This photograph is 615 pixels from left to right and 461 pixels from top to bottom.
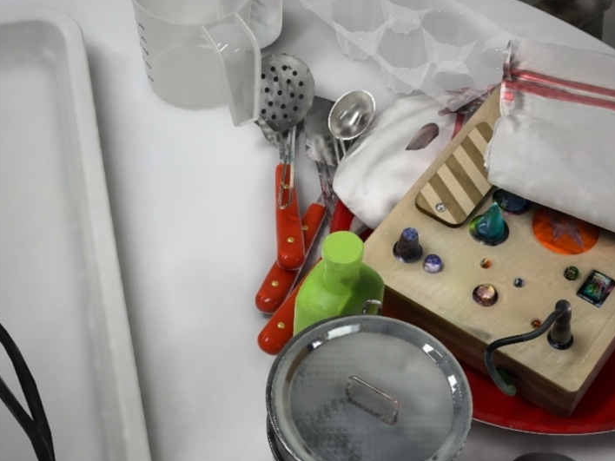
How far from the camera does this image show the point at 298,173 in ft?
3.15

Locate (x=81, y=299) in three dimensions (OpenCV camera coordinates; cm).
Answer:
(-13.5, 4.1, 88.5)

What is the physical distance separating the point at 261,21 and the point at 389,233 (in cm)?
22.1

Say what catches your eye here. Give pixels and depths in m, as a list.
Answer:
- clear measuring cup (193, 49): 0.942 m
- skimmer (288, 77): 0.985 m
- pot lid (376, 385): 0.739 m

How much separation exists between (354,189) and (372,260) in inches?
3.00

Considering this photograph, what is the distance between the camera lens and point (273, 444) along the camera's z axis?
749mm

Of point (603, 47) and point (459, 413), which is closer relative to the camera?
point (459, 413)

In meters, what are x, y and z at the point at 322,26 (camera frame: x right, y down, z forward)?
(0.011, -0.145, 1.051)

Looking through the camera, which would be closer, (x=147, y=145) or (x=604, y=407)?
(x=604, y=407)

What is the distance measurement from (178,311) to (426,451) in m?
0.22

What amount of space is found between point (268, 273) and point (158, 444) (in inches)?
5.06

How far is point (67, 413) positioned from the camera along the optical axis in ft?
2.73

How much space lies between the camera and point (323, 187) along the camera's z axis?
0.94 metres

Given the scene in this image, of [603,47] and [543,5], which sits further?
[543,5]

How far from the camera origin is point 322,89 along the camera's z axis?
101.0 cm

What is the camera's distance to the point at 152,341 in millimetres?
873

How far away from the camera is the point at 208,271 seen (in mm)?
907

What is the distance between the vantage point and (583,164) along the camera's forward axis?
0.84 metres
